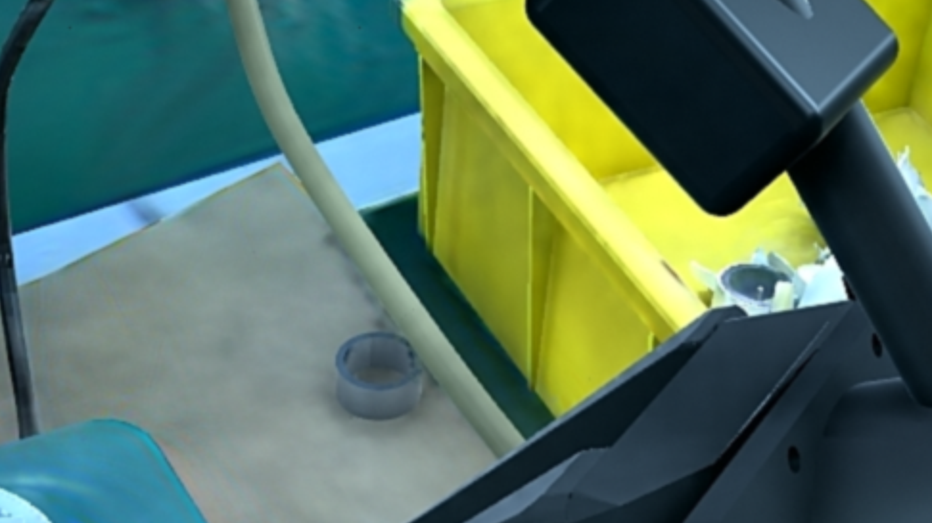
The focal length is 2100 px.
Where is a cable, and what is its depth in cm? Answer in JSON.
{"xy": [20, 382], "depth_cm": 55.1}
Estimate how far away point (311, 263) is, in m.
0.618
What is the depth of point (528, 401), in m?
0.592
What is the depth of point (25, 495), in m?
0.476
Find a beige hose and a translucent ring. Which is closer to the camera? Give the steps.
Beige hose: at (349, 221), depth ≈ 46.8 cm
Translucent ring: at (394, 357), depth ≈ 58.0 cm
Depths: 46.8 < 58.0
Closer: beige hose
